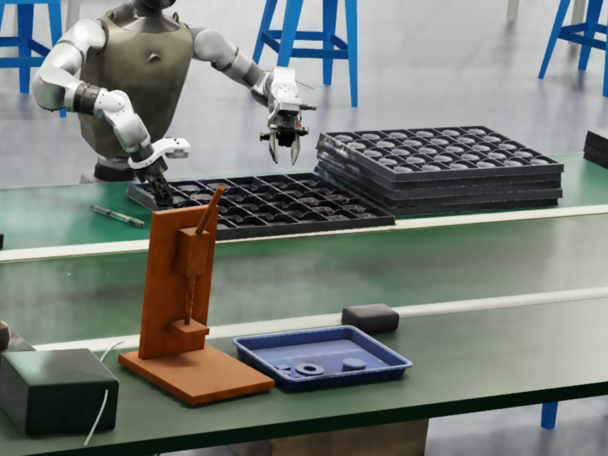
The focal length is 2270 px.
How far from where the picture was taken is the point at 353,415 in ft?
11.90

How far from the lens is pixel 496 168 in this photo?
15.716ft

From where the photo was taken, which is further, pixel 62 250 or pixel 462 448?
pixel 462 448

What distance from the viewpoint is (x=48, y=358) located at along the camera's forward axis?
347.5 cm

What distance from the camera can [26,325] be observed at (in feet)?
12.62

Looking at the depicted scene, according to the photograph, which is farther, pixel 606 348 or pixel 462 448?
pixel 462 448

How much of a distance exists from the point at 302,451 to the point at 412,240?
847 millimetres

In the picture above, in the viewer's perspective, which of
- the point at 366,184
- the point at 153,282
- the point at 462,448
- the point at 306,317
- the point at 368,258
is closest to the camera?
the point at 153,282

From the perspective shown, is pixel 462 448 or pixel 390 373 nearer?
pixel 390 373

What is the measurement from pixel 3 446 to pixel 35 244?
95.5 centimetres

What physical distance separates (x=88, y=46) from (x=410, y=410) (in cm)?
124.9

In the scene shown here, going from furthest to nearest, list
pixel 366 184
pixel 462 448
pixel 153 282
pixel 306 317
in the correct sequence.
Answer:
pixel 462 448 → pixel 366 184 → pixel 306 317 → pixel 153 282

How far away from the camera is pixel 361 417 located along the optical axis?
3.63 metres

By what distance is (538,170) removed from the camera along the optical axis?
15.910 ft

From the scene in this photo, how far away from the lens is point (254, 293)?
4137 mm

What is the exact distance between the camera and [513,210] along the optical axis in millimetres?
4830

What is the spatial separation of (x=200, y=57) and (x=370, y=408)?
1.29 meters

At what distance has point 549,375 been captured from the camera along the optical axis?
12.768 feet

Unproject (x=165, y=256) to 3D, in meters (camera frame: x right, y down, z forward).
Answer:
(-0.224, 0.045, 3.646)

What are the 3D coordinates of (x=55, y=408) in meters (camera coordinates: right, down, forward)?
(-0.372, 0.270, 3.388)

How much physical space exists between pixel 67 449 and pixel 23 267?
2.708 feet

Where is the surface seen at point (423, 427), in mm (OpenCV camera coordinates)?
(282, 472, 5381)

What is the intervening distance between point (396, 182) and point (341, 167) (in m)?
0.20
